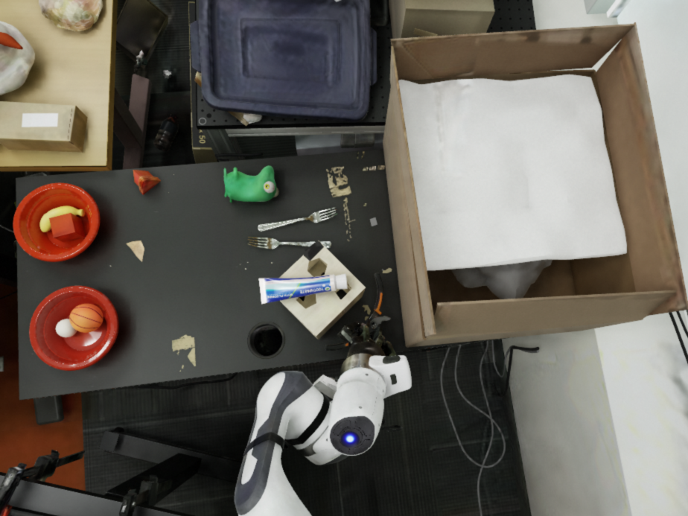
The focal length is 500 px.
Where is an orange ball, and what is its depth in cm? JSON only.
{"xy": [81, 322], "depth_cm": 102.9}
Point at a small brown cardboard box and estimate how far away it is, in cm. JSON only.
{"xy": [61, 129], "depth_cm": 108.5}
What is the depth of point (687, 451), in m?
1.148
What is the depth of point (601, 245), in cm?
95.1
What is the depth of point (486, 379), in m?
1.899
